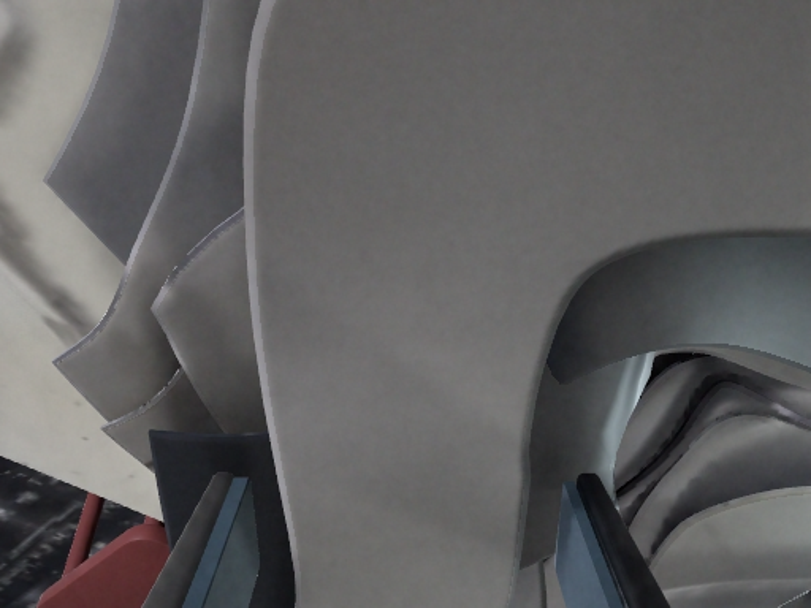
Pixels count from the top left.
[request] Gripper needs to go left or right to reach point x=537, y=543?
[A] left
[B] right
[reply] B
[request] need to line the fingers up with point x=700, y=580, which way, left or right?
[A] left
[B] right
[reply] B
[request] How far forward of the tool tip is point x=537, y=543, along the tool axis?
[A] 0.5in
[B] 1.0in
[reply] A
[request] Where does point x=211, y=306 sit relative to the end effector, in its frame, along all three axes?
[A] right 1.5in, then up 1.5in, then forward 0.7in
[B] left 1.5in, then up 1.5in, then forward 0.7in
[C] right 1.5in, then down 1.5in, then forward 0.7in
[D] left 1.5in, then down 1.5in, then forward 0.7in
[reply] B
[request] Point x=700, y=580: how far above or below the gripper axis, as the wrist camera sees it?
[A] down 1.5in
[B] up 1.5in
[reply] A
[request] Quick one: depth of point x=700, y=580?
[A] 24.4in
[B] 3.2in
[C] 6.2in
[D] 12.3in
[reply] C
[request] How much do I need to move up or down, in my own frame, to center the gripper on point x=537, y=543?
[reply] Down 0.7in.
